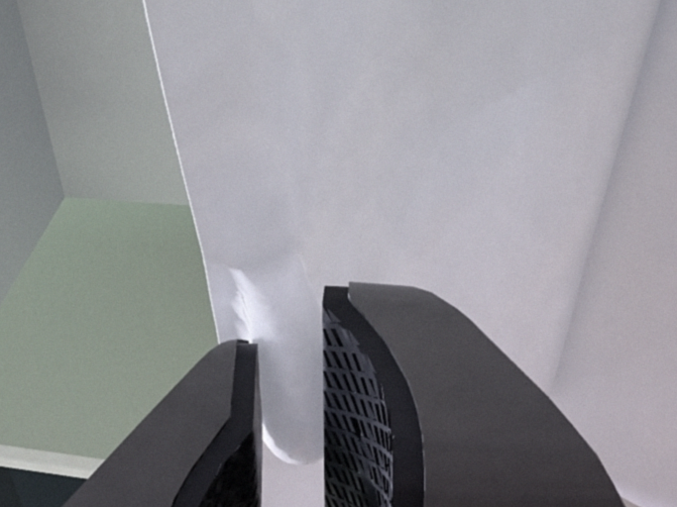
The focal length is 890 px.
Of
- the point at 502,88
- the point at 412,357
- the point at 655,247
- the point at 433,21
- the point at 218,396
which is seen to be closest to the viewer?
the point at 412,357

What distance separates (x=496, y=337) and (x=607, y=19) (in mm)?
79

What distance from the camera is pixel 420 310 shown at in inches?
3.26

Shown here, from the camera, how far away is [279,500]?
0.182 m

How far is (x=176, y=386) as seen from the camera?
0.325 ft

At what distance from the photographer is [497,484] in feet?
0.231

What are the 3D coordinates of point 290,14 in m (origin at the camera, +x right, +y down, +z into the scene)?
(-0.006, -0.029, 0.106)

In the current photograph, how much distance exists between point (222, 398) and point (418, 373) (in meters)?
0.030

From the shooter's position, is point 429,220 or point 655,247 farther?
point 655,247

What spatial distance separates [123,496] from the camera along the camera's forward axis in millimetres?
88

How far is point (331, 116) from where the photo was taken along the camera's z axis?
0.377ft

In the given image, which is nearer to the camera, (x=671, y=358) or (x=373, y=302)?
(x=373, y=302)

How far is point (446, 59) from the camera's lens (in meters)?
0.134

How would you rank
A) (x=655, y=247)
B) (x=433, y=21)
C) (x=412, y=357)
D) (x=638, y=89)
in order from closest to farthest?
(x=412, y=357) < (x=433, y=21) < (x=638, y=89) < (x=655, y=247)

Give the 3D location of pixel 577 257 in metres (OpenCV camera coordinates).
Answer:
(0.057, 0.001, 0.213)

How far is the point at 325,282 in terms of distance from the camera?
0.412 feet

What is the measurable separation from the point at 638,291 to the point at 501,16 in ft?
0.327

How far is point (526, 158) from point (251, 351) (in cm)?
8.4

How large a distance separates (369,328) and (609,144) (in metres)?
0.125

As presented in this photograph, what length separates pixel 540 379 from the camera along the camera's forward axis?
0.242 meters

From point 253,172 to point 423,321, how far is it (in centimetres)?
3.5

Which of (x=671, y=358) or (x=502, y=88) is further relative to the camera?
(x=671, y=358)

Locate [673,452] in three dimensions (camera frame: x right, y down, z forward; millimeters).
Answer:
(89, 53, 239)
